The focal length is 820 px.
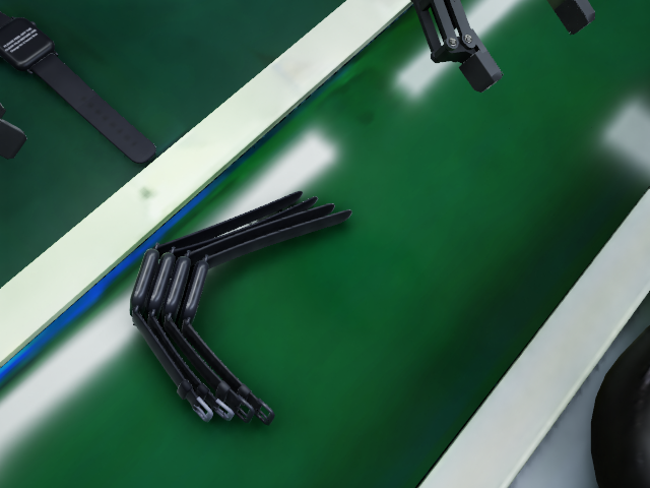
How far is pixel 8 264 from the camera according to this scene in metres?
0.56

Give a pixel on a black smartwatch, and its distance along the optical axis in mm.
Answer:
(147, 273), 535 mm

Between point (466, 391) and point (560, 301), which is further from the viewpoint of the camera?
point (560, 301)

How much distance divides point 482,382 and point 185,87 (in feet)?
1.05

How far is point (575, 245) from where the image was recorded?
637 mm

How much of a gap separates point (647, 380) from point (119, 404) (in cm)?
35.1

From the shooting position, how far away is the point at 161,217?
0.59 m

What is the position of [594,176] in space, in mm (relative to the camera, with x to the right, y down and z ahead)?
(219, -55, 669)

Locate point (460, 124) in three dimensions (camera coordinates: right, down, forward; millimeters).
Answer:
(111, -97, 672)

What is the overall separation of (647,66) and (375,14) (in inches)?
9.74

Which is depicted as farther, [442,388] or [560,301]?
[560,301]

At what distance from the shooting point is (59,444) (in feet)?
1.70

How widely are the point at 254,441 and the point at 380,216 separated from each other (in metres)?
0.20

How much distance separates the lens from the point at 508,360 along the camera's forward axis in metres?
0.59

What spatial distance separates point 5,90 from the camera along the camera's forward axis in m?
0.62

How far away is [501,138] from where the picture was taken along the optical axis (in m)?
0.67

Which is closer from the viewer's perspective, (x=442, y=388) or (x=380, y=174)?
(x=442, y=388)

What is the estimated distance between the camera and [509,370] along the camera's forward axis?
57.8 cm
